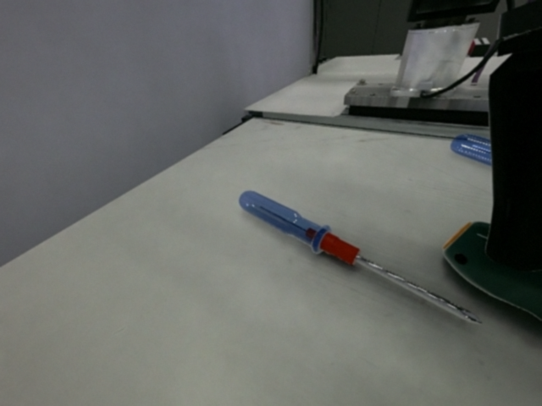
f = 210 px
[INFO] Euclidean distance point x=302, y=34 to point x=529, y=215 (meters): 0.634
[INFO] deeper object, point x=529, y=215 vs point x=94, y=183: point x=94, y=183
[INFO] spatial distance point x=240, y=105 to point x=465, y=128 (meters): 0.358
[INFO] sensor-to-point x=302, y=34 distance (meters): 0.538
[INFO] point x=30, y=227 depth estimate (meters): 0.220
